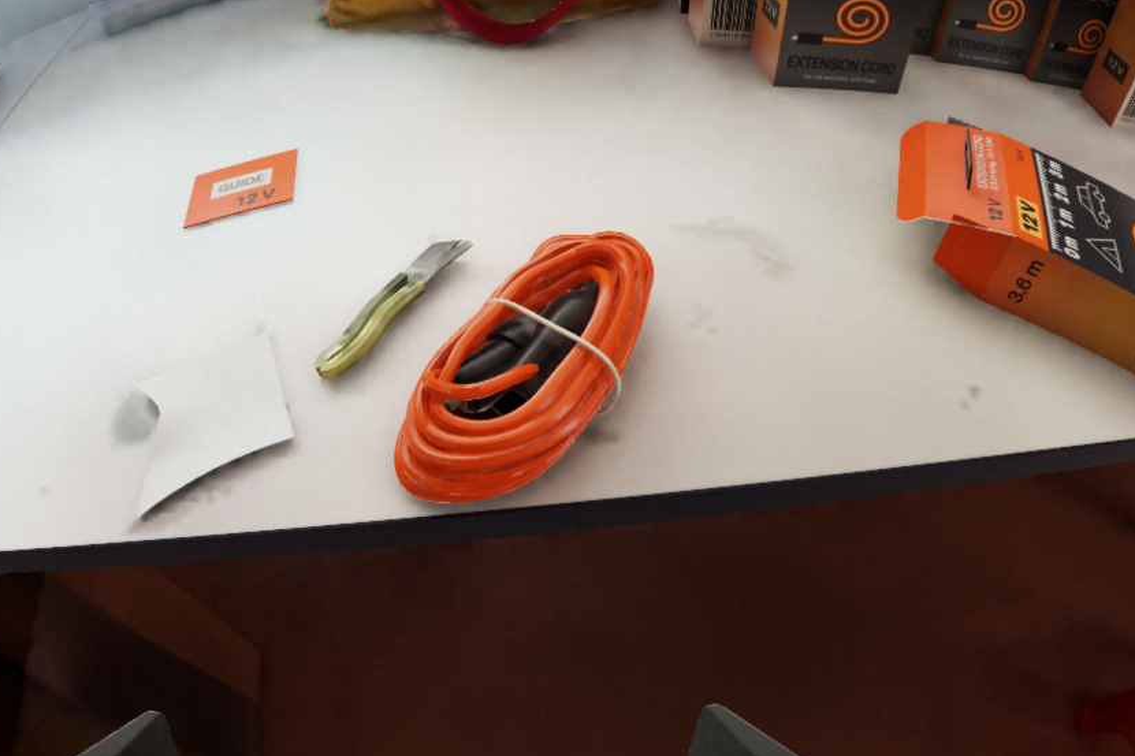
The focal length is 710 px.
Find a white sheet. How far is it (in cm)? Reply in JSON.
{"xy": [193, 408], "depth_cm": 32.5}
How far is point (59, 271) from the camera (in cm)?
40.3
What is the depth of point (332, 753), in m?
0.961
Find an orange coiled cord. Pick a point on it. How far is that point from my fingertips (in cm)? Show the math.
Where the fingertips would meet: pixel (430, 747), depth: about 10.9 cm
Orange coiled cord: pixel (486, 457), depth: about 26.1 cm
Forward = object depth - fingertip depth = 26.1 - 10.9 = 15.2 cm
Right of the fingertips: about 1.0 cm
Down from the fingertips: about -5.2 cm
Straight-line distance = sqrt(forward^2 + right^2 + down^2) = sqrt(15.2^2 + 1.0^2 + (-5.2)^2) = 16.1 cm
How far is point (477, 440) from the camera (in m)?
0.261
